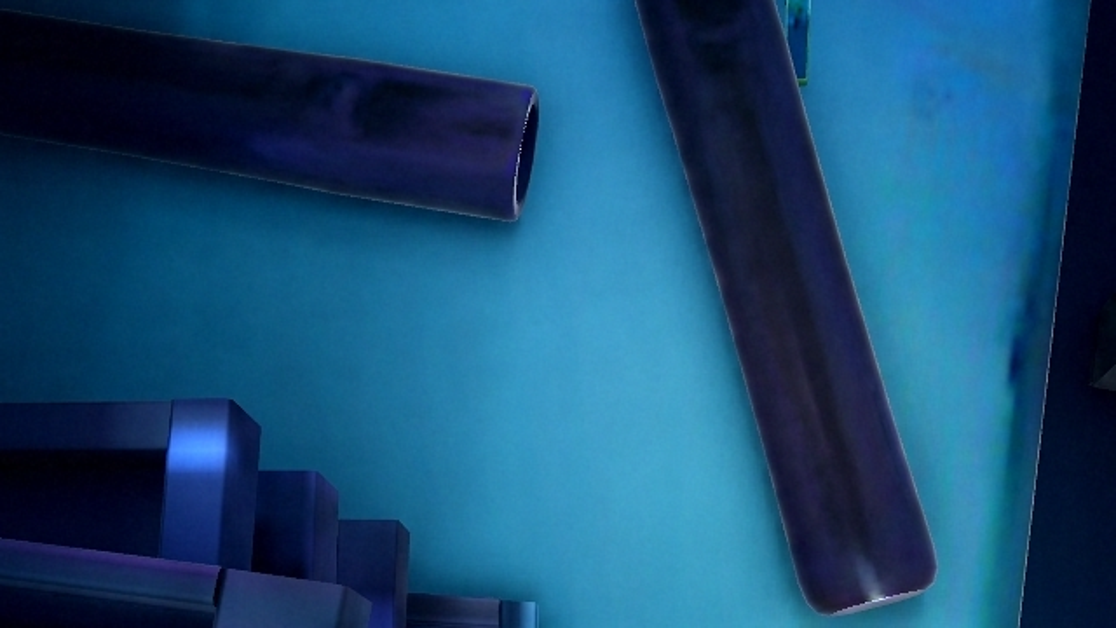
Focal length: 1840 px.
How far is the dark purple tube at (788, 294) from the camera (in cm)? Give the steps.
True size ≈ 3.0 cm
Endpoints: (725, 312), (850, 277)
Size in the image = √((850 − 725)² + (312 − 277)²) = 130 px
Depth = focal length × true size ÷ size in the image = 1840 × 3.0 ÷ 130 = 42.5 cm
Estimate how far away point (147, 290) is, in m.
0.459
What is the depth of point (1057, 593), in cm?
122.5
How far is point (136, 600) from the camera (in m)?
0.207
